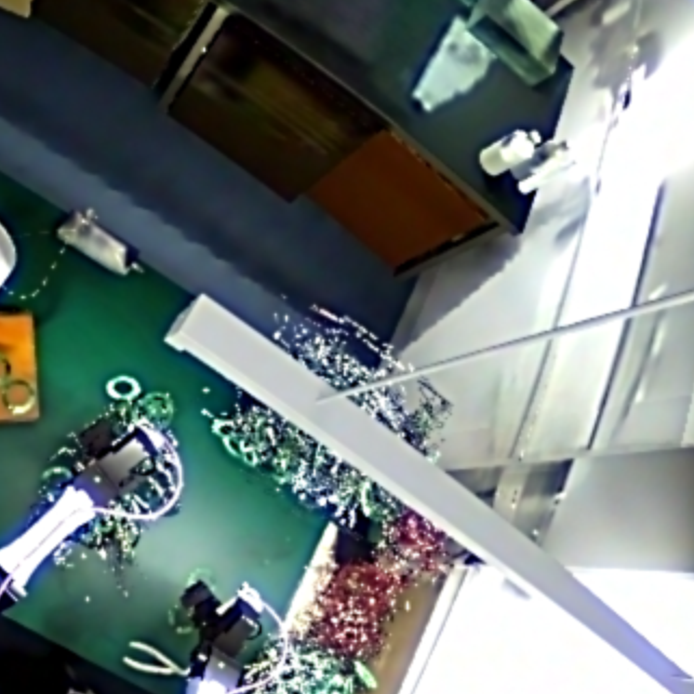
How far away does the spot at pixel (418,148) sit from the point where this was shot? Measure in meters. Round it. 2.2 meters.
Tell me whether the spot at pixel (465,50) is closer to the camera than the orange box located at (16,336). No.
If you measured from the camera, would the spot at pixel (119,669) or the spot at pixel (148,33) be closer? The spot at pixel (119,669).
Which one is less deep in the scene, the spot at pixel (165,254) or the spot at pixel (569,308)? The spot at pixel (569,308).
